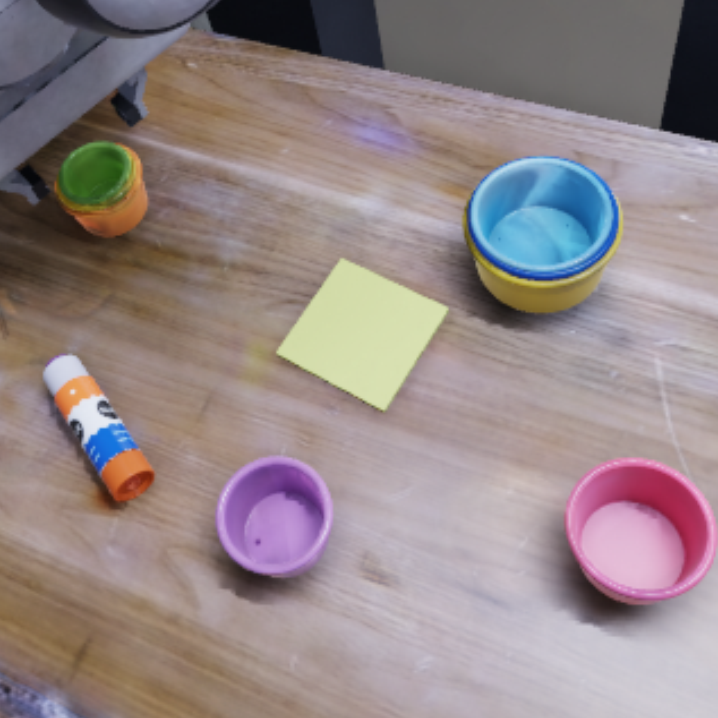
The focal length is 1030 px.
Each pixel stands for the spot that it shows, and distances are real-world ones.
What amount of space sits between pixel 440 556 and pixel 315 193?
9.97 inches

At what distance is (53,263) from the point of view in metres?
0.689

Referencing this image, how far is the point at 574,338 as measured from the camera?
2.037 ft

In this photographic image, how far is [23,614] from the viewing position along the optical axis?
58.5cm

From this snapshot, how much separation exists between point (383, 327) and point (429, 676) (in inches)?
7.78

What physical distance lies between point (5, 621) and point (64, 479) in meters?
0.086

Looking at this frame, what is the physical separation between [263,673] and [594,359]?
254mm

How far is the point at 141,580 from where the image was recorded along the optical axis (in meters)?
0.586

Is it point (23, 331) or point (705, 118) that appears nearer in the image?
point (23, 331)

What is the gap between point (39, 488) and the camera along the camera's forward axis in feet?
2.026

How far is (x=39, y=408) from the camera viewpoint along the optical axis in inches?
25.24

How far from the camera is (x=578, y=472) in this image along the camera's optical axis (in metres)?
0.587

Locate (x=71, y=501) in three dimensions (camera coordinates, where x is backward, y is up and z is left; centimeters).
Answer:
(-61.2, -8.5, 17.2)

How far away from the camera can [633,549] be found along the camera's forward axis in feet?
1.842

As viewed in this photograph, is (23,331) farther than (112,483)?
Yes

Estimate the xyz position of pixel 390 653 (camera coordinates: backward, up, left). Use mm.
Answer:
(-556, -150, -14)
